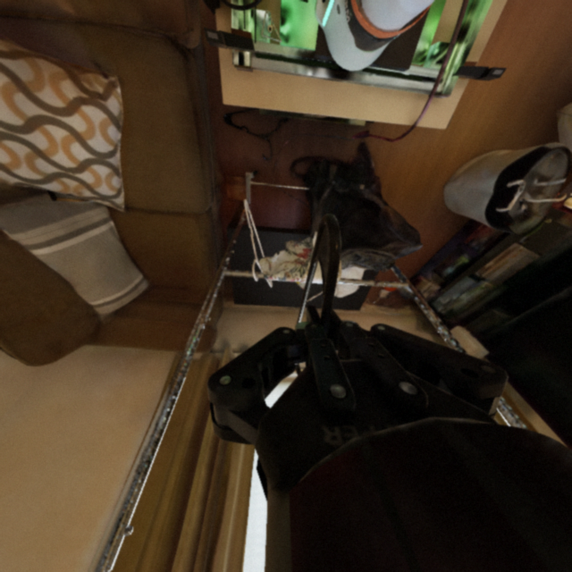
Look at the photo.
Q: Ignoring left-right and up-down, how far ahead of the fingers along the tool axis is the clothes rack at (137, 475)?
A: approx. 0.045m
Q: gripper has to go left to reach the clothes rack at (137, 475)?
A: yes
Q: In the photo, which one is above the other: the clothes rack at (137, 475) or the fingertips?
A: the fingertips
